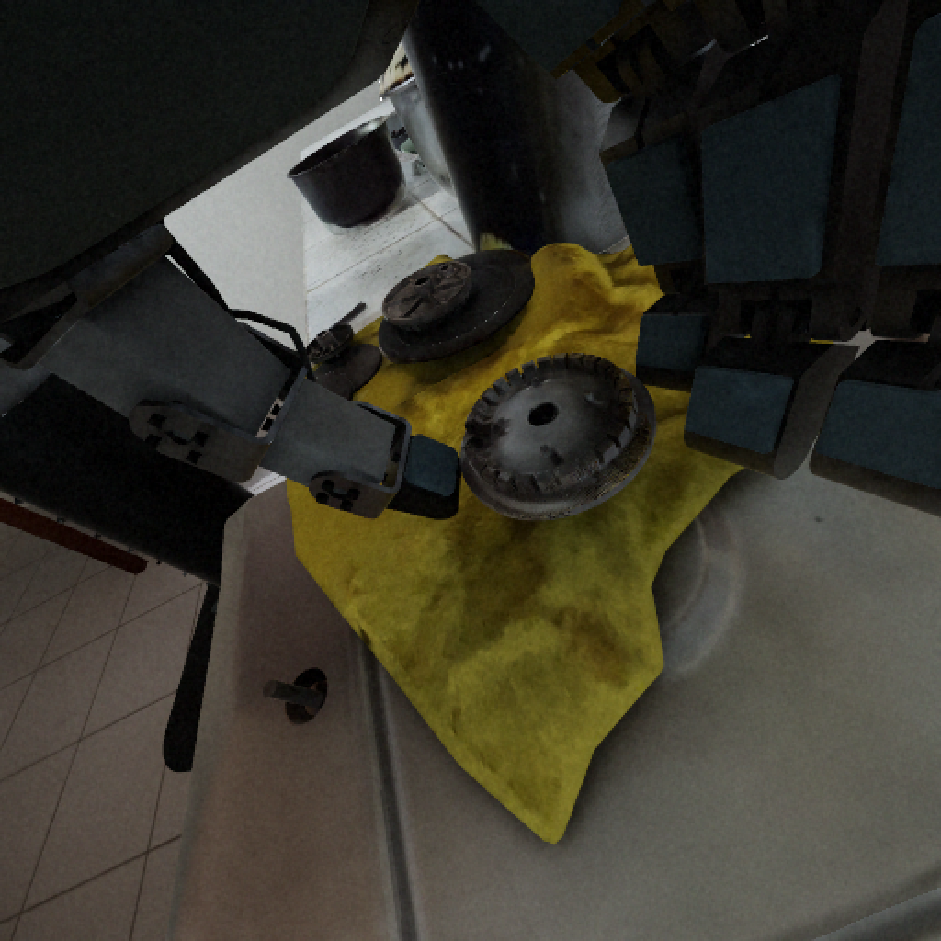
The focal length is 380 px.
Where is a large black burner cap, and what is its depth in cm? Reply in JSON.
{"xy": [493, 289], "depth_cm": 28.2}
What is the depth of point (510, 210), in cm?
28.3
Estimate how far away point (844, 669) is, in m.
0.112
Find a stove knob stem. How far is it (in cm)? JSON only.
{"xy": [300, 693], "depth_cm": 15.5}
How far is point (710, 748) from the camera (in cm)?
11.3
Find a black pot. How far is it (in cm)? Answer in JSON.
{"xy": [357, 186], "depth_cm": 54.7}
